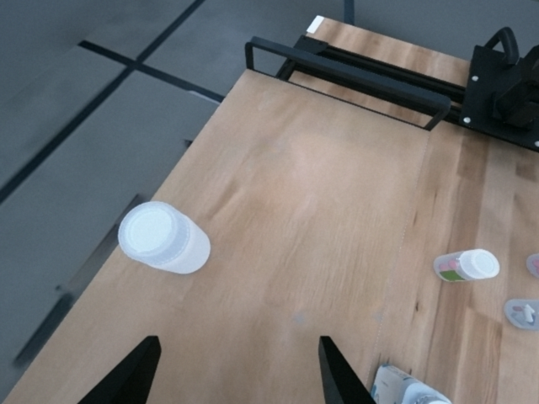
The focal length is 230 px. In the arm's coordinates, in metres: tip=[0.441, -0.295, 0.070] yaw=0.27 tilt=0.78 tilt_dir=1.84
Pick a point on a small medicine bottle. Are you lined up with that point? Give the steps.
Small medicine bottle: at (450, 273)
Spot straight below the gripper: (251, 322)
Offset right in the picture ≈ 0.237 m
Offset up in the picture ≈ 0.042 m
Picture right, in the arm's axes = (cos(yaw), sin(yaw)) = (cos(0.27), sin(0.27)) = (0.964, 0.267)
Picture up, in the arm's axes = (-sin(yaw), cos(yaw)) = (-0.267, 0.964)
Move = offset right · picture right + offset up · picture up = 0.237 · (0.964, 0.267) + 0.042 · (-0.267, 0.964) = (0.217, 0.104) m
New position = tip + move = (0.441, -0.295) + (0.217, 0.104) = (0.658, -0.191) m
Length of the move = √(0.217² + 0.104²) = 0.241 m
Lined up (within 0.02 m)? 0.241 ≥ 0.02, so no
